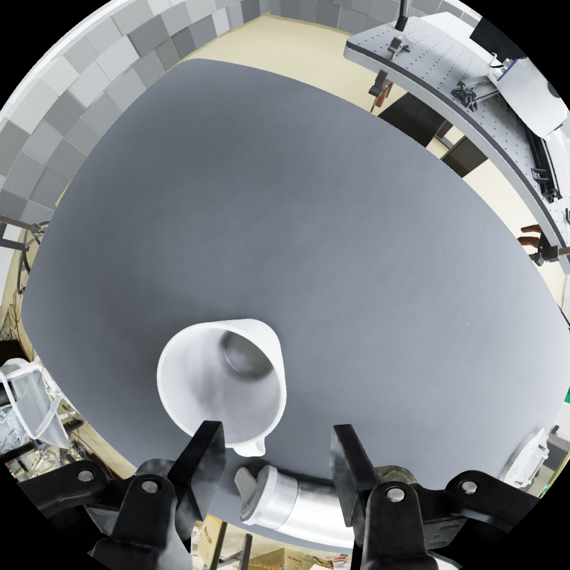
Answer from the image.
(1) So how far away from us is the white mug at (x=198, y=376) in this picture in inches? No need to be exact.
Solution: 7 inches
(2) So how far away from us is pixel (x=496, y=230) in this picture in inches? No need to be exact.
Solution: 10 inches
(3) So how far away from us is pixel (x=476, y=249) in this picture in inches? No need to be exact.
Solution: 10 inches
(4) So how far away from us is pixel (x=409, y=411) in this picture in inches? No need to be exact.
Solution: 9 inches
(5) So how far away from us is pixel (x=251, y=446) in this picture in inches? No need to be exact.
Solution: 6 inches
(6) So how far away from us is pixel (x=195, y=283) in this picture in inches? No need to be exact.
Solution: 10 inches
(7) Which sits closer to the camera, pixel (x=113, y=329) or pixel (x=212, y=440), in this frame?
Solution: pixel (x=212, y=440)
